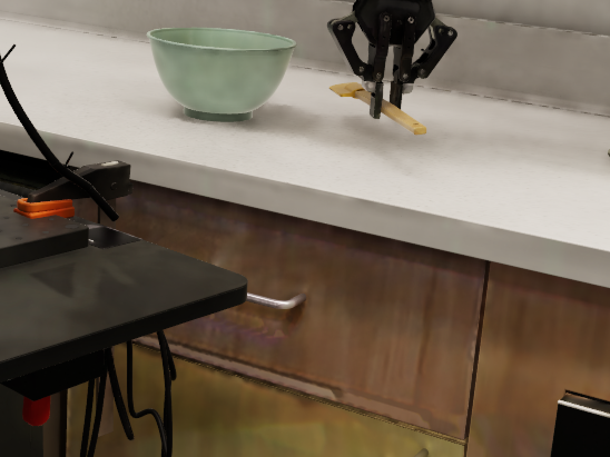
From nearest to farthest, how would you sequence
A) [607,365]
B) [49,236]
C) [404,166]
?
[49,236] < [607,365] < [404,166]

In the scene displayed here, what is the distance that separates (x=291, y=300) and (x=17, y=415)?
0.394 m

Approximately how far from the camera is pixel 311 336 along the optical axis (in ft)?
3.654

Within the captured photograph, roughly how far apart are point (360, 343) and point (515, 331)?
15.3cm

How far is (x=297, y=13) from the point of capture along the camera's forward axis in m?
1.725

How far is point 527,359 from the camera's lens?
1009 millimetres

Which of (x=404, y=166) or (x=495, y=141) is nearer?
(x=404, y=166)

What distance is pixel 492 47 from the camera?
1.590 meters

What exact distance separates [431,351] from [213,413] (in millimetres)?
256

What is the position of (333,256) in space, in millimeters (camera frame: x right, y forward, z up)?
(26, 1083, -25)

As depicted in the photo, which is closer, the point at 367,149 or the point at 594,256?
the point at 594,256

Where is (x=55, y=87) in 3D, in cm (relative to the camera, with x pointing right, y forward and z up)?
(-30.2, 143.0, 17.1)

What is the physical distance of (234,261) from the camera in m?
1.138

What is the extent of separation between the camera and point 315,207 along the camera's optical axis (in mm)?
1058

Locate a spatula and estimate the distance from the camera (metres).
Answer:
(389, 107), 1.195 metres

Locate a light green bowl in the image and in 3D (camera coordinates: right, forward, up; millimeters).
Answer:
(206, 63), at (-104, 1246, 174)

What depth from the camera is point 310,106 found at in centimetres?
143.7

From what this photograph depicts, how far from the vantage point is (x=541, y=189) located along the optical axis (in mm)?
1114

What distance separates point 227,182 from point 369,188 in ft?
0.438
